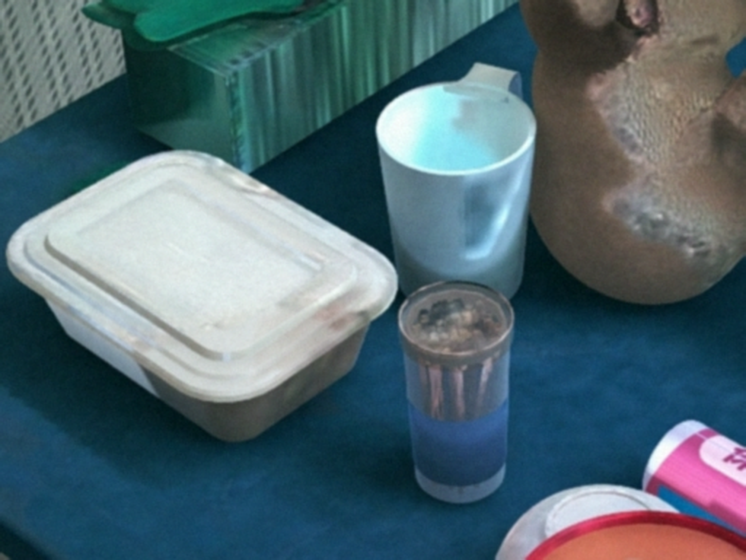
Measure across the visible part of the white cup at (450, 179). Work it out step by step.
True span ~ 7.4 cm
Edges: (383, 178), (531, 182)
Span in pixels = sqrt((531 - 383)**2 + (182 - 178)**2) = 148 px
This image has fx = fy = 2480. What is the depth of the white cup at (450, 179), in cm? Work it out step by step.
Depth = focal length * true span / span in pixels = 2480 * 7.4 / 148 = 124.0 cm
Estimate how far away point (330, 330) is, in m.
1.185
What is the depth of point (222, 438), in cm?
120.3
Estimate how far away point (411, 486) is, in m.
1.181
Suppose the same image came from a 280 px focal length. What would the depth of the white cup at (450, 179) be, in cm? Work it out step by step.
Depth = focal length * true span / span in pixels = 280 * 7.4 / 148 = 14.0 cm
